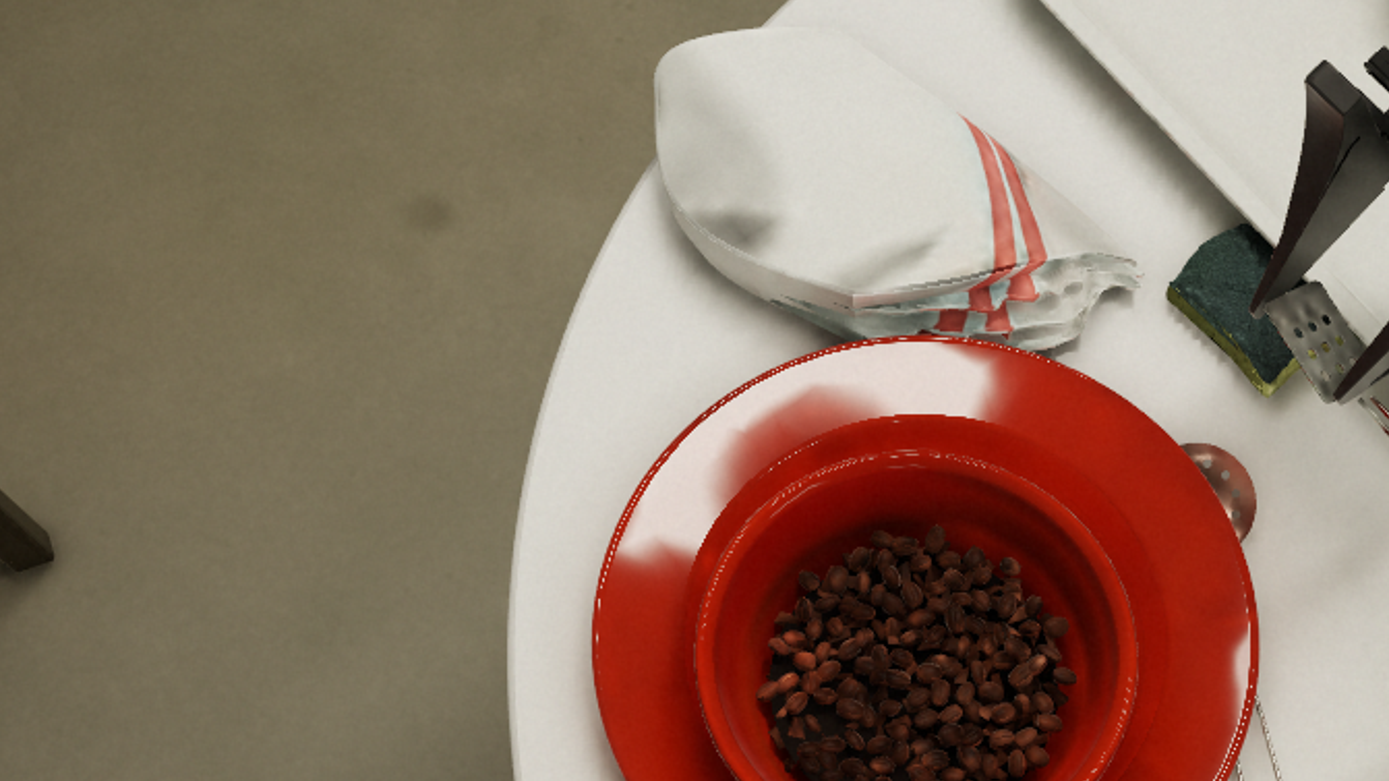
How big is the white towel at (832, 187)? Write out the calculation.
True span: about 21.9 cm
Endpoints: (658, 66), (1057, 344)
Span in pixels = sqrt((1057 - 658)^2 + (344 - 66)^2) = 486 px
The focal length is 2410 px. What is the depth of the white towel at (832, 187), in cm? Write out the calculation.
Distance from the camera = focal length * true span / span in pixels = 2410 * 21.9 / 486 = 108.6 cm
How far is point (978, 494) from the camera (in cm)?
93.6
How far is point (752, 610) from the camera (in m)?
0.920
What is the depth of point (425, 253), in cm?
192.0
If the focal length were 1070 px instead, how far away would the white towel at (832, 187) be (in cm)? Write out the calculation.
Distance from the camera = focal length * true span / span in pixels = 1070 * 21.9 / 486 = 48.2 cm
